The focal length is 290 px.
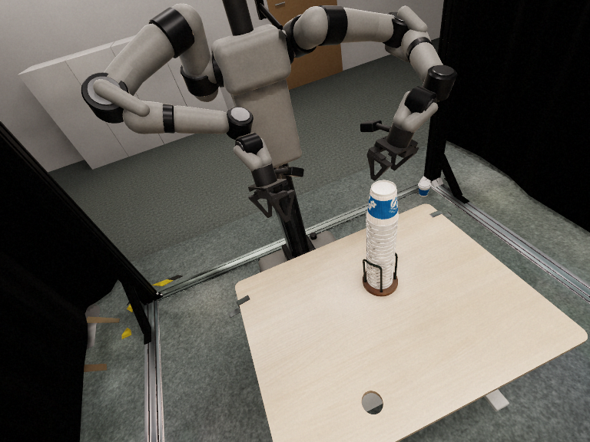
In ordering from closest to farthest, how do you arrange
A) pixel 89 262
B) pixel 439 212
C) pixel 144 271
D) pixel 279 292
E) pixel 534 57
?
pixel 279 292, pixel 439 212, pixel 534 57, pixel 89 262, pixel 144 271

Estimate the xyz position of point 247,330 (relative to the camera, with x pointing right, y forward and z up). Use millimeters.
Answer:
(-145, 903, -337)

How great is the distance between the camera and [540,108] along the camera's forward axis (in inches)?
64.96

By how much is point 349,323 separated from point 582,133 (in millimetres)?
1559

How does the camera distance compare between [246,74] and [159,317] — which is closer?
[246,74]

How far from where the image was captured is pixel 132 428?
135.6 centimetres

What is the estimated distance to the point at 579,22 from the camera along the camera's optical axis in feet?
4.40

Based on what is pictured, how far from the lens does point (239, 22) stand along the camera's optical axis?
762 millimetres

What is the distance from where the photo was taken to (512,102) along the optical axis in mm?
1813

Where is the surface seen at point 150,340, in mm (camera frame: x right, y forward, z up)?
(-811, 1645, -669)

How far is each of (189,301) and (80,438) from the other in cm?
76.6

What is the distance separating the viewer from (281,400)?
74.3cm

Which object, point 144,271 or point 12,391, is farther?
point 144,271

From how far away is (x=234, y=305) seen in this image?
1732 millimetres

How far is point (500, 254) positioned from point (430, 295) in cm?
106.0

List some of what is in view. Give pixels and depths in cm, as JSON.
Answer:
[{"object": "black wire cup holder", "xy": [386, 291], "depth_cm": 88.9}]

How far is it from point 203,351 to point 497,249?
1.72 metres

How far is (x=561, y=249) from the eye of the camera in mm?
1576
